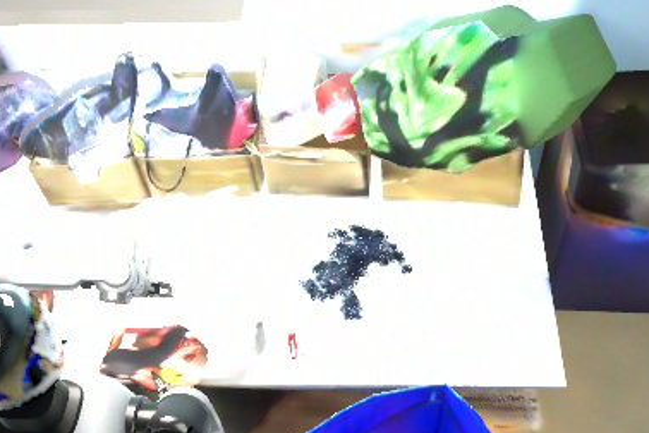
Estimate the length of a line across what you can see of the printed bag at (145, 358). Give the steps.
Physical size ≈ 25.8 cm
Edges: (101, 361), (207, 355)
Size in pixels = sqrt((207 - 101)^2 + (361 - 355)^2) = 106 px
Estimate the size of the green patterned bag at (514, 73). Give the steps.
Physical size ≈ 68.9 cm
Edges: (362, 128), (605, 41)
Size in pixels = sqrt((605 - 362)^2 + (128 - 41)^2) = 258 px
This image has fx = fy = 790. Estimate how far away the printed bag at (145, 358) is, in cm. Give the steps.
Depth = focal length * physical size / size in pixels = 790 * 25.8 / 106 = 192.3 cm
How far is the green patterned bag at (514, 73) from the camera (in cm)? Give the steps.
Depth = focal length * physical size / size in pixels = 790 * 68.9 / 258 = 211.0 cm
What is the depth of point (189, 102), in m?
2.256
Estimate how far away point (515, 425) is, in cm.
235.7
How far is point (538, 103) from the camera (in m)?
2.032
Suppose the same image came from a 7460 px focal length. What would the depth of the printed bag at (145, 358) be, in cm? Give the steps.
Depth = focal length * physical size / size in pixels = 7460 * 25.8 / 106 = 1815.7 cm
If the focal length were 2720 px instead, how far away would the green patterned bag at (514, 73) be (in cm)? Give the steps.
Depth = focal length * physical size / size in pixels = 2720 * 68.9 / 258 = 726.4 cm
